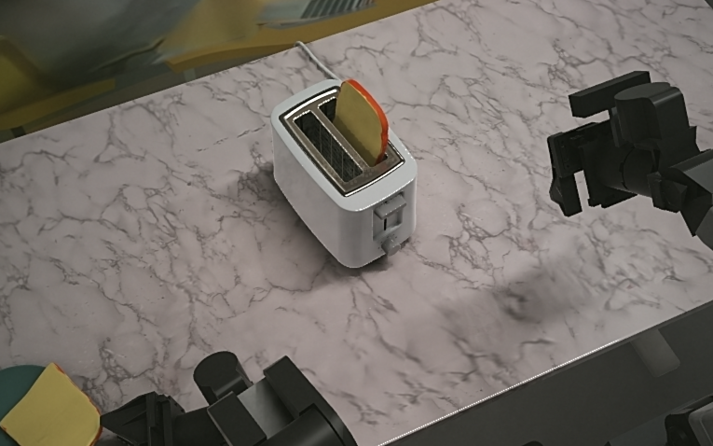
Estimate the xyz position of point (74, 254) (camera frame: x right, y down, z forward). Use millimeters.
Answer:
(-426, 47, 1271)

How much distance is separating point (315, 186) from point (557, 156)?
0.335 meters

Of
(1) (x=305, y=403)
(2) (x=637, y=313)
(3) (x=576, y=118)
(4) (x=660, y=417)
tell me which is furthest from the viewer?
(3) (x=576, y=118)

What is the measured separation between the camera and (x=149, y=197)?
52.12 inches

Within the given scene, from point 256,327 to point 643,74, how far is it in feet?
2.041

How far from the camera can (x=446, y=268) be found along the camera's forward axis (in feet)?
4.136

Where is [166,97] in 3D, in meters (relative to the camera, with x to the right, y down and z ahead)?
(-0.322, -0.212, 1.427)

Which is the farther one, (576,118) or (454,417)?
(576,118)

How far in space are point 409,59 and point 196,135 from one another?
393 millimetres

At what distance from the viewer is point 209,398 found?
1.003 metres

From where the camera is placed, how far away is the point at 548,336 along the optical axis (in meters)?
1.204

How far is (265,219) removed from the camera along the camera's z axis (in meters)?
1.303

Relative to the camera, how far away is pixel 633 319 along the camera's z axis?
1218mm

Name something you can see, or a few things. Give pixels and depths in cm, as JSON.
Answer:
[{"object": "white toaster", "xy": [355, 212], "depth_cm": 111.7}]

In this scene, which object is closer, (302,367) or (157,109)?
(302,367)

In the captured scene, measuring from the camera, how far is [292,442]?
0.738m

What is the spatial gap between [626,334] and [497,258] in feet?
0.700

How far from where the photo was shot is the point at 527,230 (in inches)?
50.95
